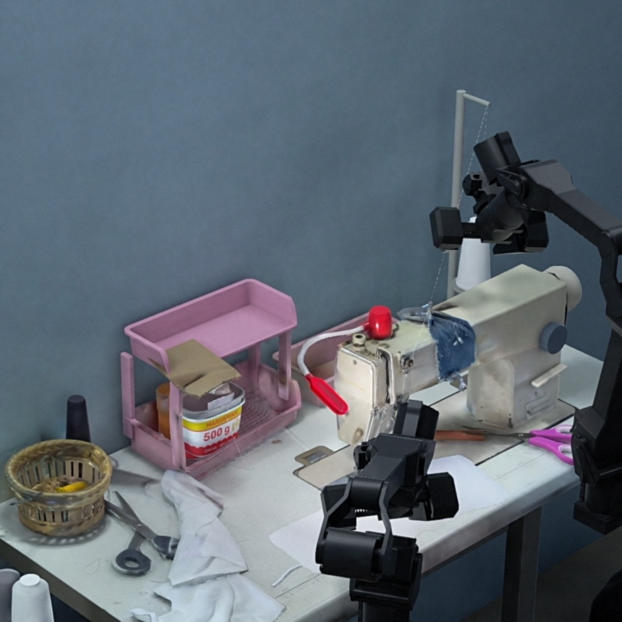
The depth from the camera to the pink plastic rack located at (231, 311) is 317 centimeters.
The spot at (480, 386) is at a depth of 319 centimeters.
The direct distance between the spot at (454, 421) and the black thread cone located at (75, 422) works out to 63 centimeters.
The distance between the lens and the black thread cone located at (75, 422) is 298 centimeters.
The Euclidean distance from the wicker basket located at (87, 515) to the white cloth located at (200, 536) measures 18 centimeters.
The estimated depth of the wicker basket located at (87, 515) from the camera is 290 centimeters.
